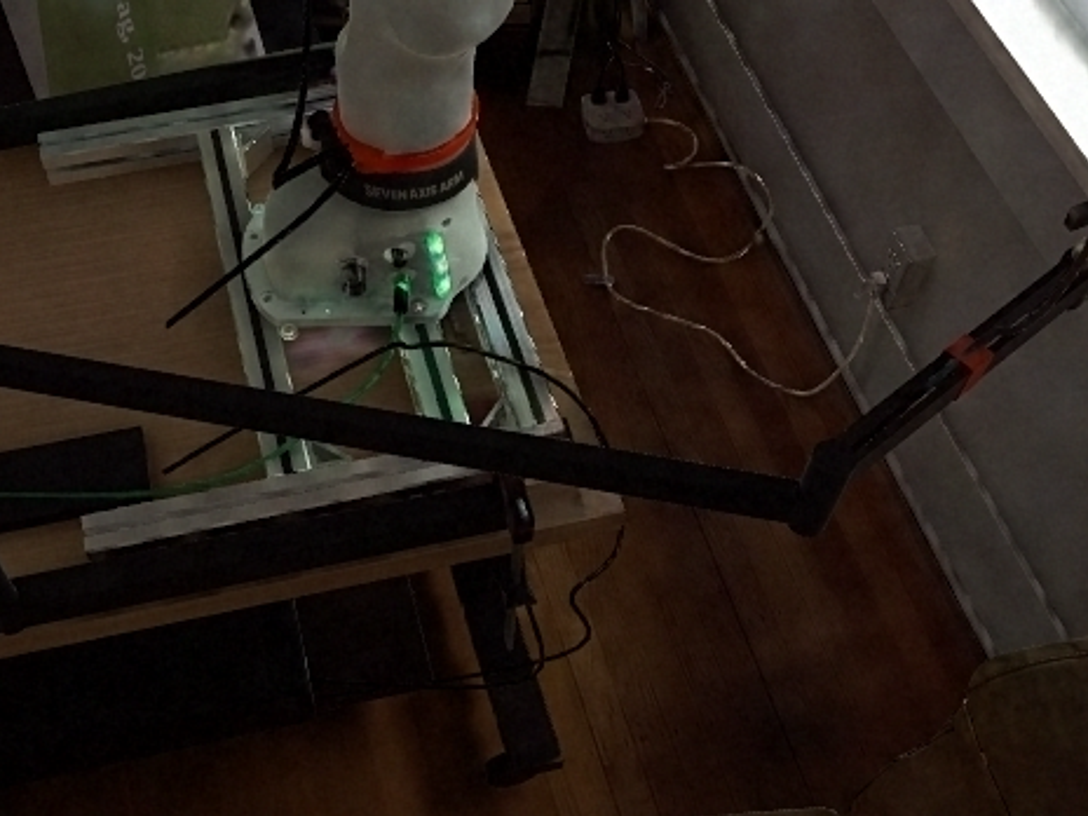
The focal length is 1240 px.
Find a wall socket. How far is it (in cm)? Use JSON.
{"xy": [906, 270], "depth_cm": 174.9}
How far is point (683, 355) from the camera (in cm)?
207.5
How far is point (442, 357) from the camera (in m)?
1.105
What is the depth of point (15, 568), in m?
1.043
